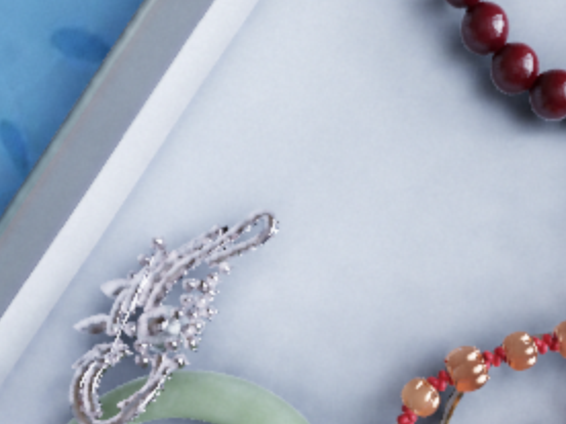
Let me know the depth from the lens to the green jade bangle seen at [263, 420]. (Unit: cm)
Maybe 13.6 cm.
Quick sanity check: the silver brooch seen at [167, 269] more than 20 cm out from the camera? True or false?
False
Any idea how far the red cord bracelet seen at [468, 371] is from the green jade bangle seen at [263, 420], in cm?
The distance is about 5.1 cm.
